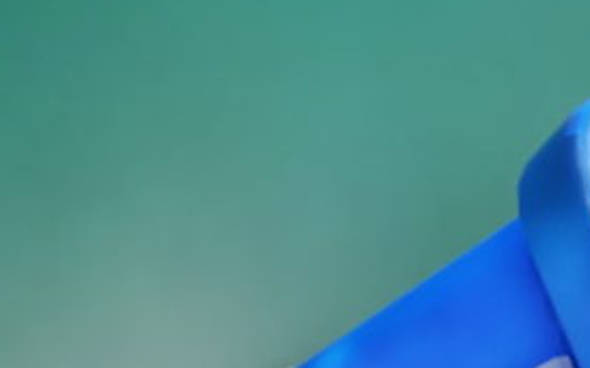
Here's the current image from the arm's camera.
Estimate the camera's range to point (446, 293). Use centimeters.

34.9 cm.

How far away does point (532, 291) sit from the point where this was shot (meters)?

0.328 m.

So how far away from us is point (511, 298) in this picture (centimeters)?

33.3 cm.

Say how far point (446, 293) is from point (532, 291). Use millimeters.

29 mm.

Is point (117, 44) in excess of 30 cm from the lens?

Yes.

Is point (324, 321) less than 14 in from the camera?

No.

